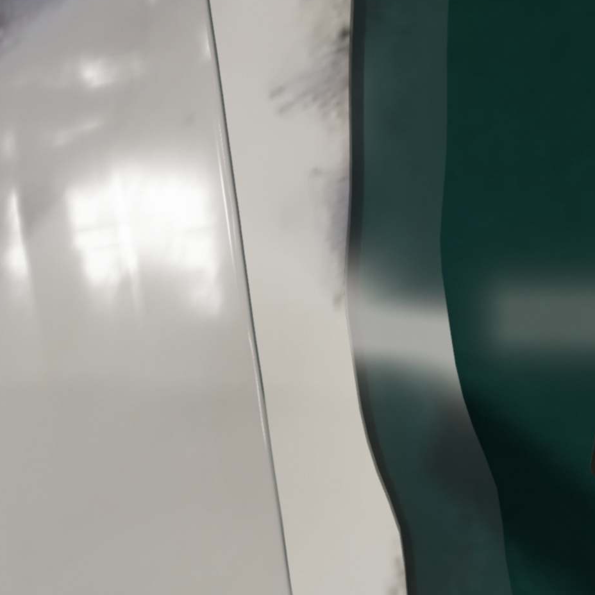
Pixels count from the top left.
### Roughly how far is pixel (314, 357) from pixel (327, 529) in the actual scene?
Approx. 56 millimeters.

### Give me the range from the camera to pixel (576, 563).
Approx. 204 millimeters.

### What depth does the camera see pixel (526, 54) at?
Approx. 212 millimeters.

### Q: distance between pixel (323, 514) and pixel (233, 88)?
Approx. 142 millimeters.

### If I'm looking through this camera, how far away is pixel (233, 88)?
Approx. 214 millimeters.

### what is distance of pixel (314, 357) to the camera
Approx. 213 millimeters.

